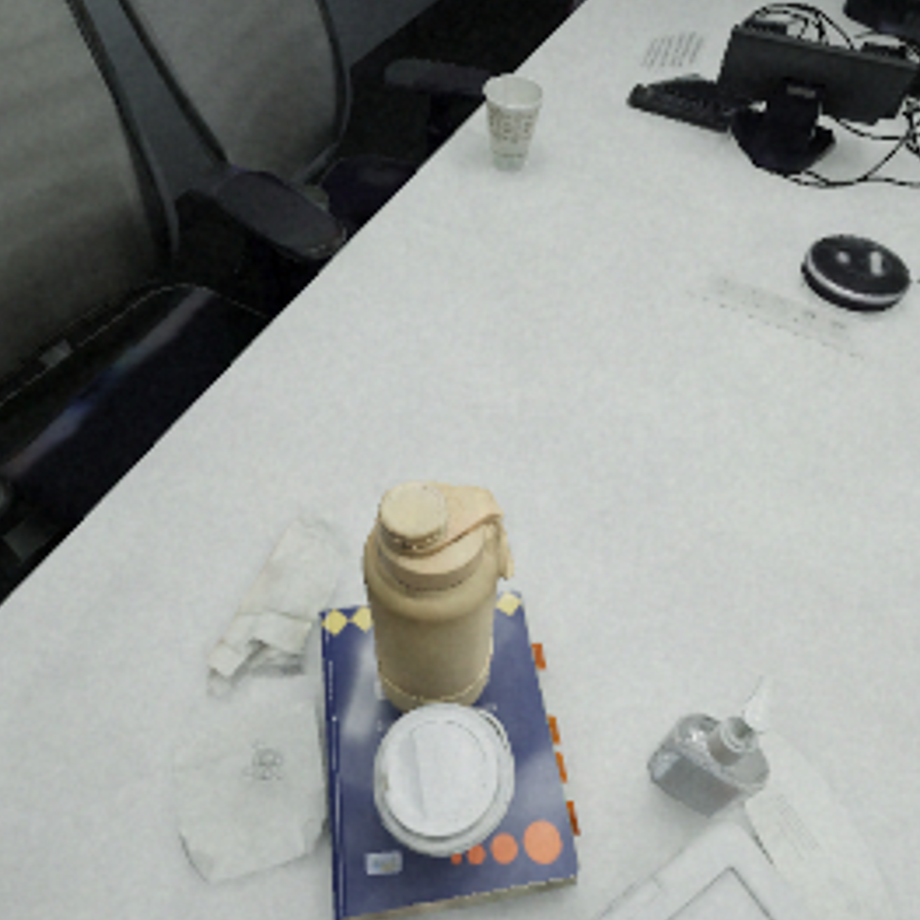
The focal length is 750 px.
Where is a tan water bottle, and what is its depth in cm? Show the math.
Location: (432, 634)
Edge pixels: (371, 620), (492, 620)
Apparent size = 492 − 371 = 121 px
Real size ≈ 8.0 cm
Distance from the camera = focal length × real size ÷ apparent size = 750 × 8.0 ÷ 121 = 49.6 cm
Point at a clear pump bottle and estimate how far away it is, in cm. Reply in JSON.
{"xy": [722, 781], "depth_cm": 55.3}
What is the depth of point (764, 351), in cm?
95.6
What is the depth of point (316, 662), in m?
0.690
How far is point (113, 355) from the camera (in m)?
1.179
